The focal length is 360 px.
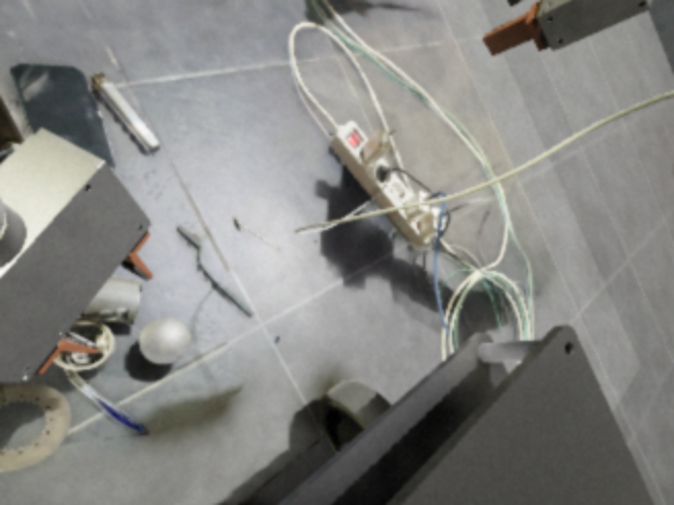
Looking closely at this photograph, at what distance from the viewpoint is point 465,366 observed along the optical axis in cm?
35.3

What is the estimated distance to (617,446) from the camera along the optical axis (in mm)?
292

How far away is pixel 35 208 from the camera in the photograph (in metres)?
0.214

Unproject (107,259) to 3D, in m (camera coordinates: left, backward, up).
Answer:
(0.168, -0.272, -0.008)

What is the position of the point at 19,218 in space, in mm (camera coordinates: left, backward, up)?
(172, -206, 16)

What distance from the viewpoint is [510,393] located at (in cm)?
24.8

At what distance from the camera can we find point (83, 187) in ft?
0.733

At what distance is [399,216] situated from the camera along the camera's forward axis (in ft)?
2.328

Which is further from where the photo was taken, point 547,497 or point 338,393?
point 338,393

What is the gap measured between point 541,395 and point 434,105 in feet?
2.496

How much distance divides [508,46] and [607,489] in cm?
47.6

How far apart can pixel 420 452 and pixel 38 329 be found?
12.06 inches

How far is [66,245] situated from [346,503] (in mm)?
267

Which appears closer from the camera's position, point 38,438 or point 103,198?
point 103,198

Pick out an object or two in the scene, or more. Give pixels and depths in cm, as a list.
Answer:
- white lighter (116,103): 53.3 cm
- white power strip (350,157): 69.4 cm
- silver piston (167,350): 42.9 cm

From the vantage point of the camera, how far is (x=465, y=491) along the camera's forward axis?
0.680ft

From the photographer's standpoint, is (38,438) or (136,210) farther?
(38,438)

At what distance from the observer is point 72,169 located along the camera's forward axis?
0.226 meters
